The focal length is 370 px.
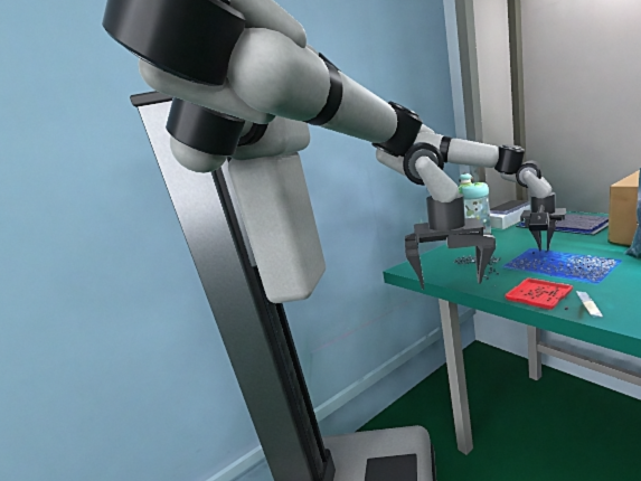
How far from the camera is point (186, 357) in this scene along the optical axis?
1.13 metres

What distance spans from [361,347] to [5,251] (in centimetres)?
101.5

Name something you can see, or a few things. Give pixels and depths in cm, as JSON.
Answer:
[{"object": "blue sheet", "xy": [545, 256], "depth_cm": 83.1}, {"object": "red tray", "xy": [540, 299], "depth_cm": 64.3}]

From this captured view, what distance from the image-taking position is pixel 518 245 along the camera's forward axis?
950 millimetres

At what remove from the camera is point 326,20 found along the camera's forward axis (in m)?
1.23

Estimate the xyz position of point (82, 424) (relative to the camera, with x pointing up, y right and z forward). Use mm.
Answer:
(-450, -536, 1033)

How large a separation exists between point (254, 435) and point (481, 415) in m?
0.84

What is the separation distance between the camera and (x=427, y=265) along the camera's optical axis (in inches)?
38.07

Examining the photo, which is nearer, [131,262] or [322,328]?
[131,262]

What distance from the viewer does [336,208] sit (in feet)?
4.31

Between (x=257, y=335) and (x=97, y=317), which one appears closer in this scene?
(x=257, y=335)

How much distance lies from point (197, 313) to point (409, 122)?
855 millimetres

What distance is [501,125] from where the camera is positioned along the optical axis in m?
1.18

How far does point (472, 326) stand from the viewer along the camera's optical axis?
1.79m

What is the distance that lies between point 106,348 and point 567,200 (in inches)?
55.78

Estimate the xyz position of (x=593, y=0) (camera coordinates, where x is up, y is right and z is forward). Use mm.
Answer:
(679, 781, 940)

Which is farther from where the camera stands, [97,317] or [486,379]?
[486,379]

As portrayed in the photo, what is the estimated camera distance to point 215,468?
1200 mm
